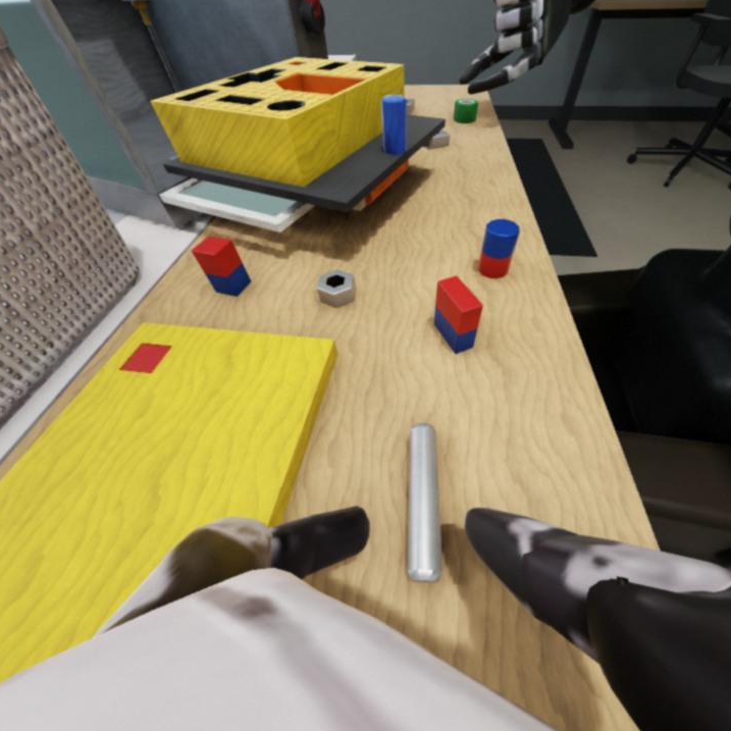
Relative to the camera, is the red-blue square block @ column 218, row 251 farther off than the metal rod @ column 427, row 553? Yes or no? Yes.
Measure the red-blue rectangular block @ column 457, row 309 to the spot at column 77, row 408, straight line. 18 cm.
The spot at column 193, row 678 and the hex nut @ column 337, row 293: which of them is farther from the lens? The hex nut @ column 337, row 293.
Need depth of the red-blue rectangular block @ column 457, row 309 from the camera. 15 cm.
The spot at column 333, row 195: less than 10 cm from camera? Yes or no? No.
